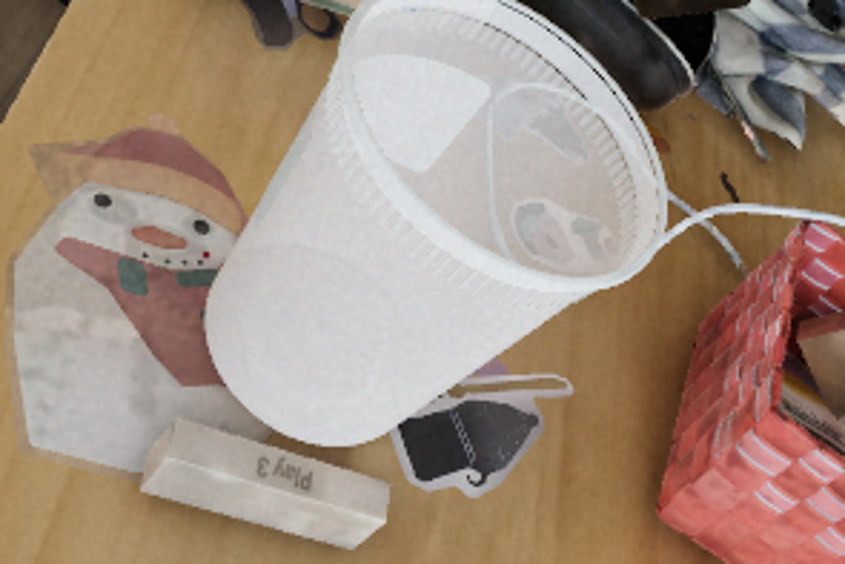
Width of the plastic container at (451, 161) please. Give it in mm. 100
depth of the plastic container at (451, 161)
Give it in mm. 457
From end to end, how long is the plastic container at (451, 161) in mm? 164
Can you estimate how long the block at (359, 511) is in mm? 78
